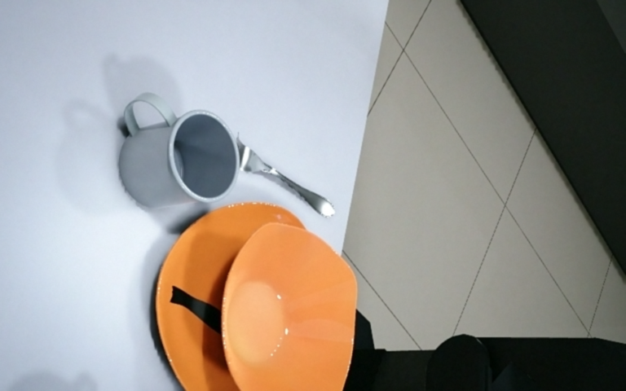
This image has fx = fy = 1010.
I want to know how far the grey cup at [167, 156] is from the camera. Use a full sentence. The camera sees the grey cup at [167, 156] at a depth of 36.4 inches.
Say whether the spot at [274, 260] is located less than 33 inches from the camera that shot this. No
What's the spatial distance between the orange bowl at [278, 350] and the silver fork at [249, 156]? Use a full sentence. Measured point to point, the orange bowl at [278, 350] and the silver fork at [249, 156] are 8.4 inches apart.
